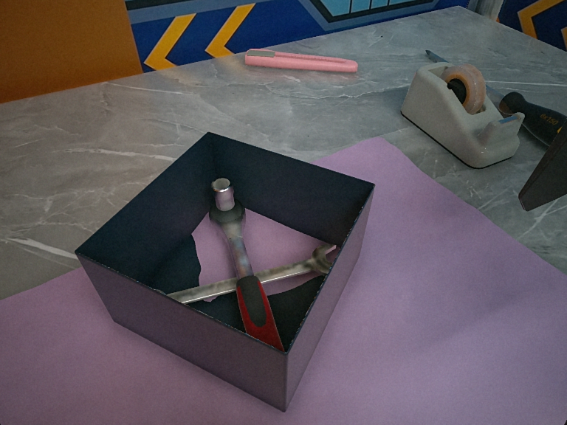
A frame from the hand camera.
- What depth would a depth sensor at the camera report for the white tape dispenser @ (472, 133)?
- 37.5 cm
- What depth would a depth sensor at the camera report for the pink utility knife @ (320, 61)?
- 50.8 cm
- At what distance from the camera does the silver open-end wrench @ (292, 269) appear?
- 28.6 cm
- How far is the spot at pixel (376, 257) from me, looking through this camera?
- 30.1 cm
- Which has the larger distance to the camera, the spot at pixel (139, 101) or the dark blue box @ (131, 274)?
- the spot at pixel (139, 101)
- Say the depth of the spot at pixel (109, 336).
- 25.7 cm
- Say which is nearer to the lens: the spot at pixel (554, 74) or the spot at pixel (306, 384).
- the spot at pixel (306, 384)
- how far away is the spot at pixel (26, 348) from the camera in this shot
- 25.1 cm
